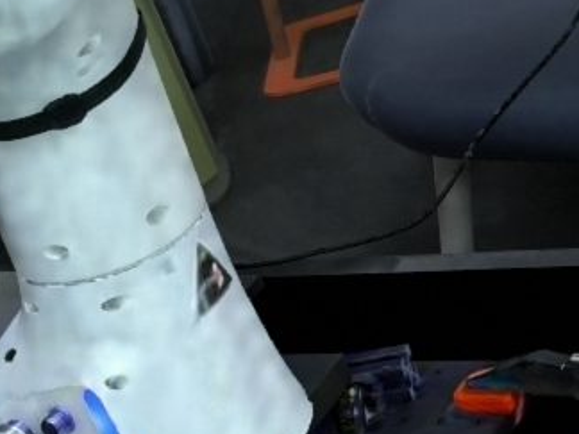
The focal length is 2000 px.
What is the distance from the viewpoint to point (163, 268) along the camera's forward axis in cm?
104.0

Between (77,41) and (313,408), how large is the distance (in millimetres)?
286

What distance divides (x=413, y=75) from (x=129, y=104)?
1.554m

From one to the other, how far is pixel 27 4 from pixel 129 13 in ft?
0.326

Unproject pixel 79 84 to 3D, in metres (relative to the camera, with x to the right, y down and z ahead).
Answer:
(-0.103, -0.065, 0.981)

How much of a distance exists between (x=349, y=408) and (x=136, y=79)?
265mm

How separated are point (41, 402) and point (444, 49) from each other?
1575 millimetres

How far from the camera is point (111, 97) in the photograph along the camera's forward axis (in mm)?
999

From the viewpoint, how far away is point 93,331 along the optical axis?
3.435 feet

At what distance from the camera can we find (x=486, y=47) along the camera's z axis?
2543mm

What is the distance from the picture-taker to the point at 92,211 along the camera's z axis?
101.7 centimetres

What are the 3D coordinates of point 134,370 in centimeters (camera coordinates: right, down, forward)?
(-8.1, 8.1, 105.0)

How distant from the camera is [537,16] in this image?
258.3 cm

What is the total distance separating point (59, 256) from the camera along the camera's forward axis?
1.033 metres

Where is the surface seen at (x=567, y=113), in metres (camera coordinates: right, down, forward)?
(0.324, -0.121, 2.346)

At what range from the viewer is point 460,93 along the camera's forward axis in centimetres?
245.9

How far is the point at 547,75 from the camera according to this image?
2396 millimetres

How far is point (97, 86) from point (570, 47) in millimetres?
1534
